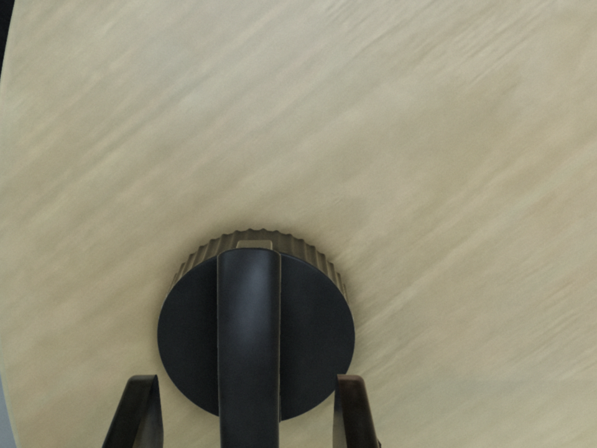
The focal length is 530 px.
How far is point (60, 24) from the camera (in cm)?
17.0
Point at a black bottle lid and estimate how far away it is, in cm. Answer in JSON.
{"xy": [246, 343], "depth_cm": 13.2}
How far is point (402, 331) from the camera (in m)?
0.20
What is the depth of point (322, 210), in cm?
18.8
